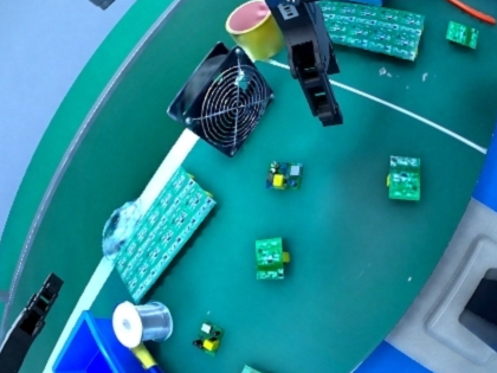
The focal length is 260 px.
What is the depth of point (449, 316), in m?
0.43
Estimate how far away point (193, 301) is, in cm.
32.6
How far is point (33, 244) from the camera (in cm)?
68.1
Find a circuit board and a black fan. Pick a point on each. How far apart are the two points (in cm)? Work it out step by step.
Circuit board: at (278, 179), depth ≈ 32.0 cm
Black fan: at (199, 110), depth ≈ 30.7 cm
Difference across the image ≈ 12.6 cm
Depth difference = 32.0 − 30.7 = 1.3 cm
Straight-line distance = √(difference across the image² + depth difference²) = √(12.6² + 1.3²) = 12.7 cm
